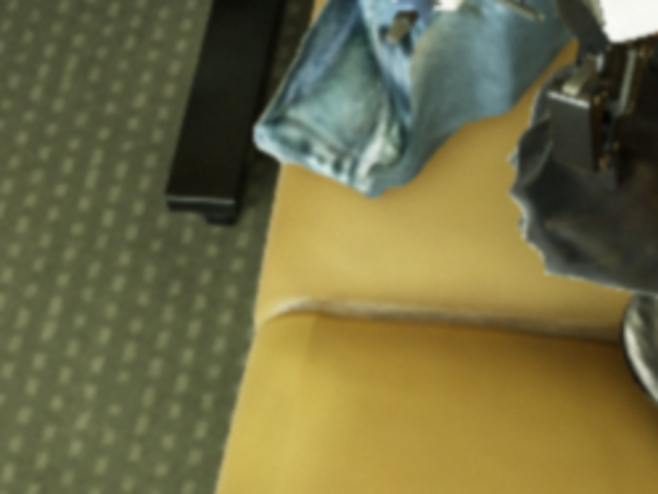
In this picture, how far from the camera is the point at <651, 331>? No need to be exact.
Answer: roughly 1.1 m
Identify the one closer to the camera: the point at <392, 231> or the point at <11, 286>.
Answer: the point at <392, 231>
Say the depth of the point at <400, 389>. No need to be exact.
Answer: roughly 1.1 m
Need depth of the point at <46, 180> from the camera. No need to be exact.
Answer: roughly 1.8 m
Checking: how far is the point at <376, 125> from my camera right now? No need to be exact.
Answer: roughly 1.2 m
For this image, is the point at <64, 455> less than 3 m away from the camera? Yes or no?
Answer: yes
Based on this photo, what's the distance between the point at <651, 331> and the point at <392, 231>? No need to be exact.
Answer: roughly 0.2 m
